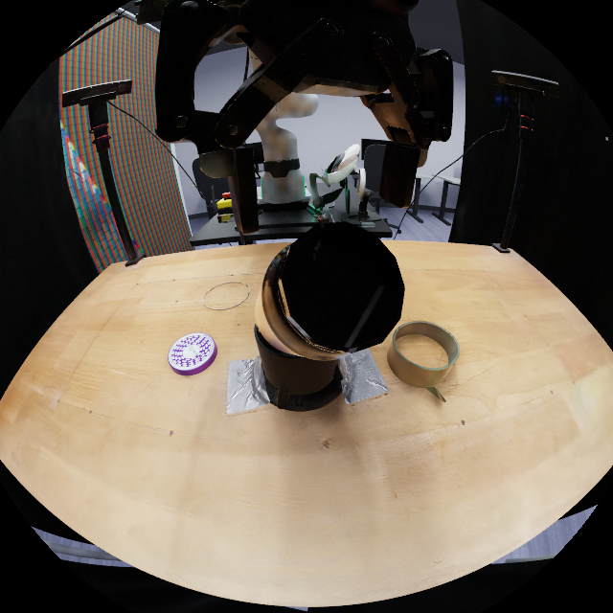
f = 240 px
Work out whether the spot at (203, 331) or the dark jar seen at (326, 283) is the more distant one.
=> The spot at (203, 331).
Give me the range from the camera to the tape roll seen at (427, 378). Round it.
=> 0.22 m.
Of the spot at (397, 152) and the white headset seen at (345, 160), which lies nearer to the camera?
=> The spot at (397, 152).
Give the depth of the spot at (526, 251) relative to the camera. Round it.
=> 0.50 m.
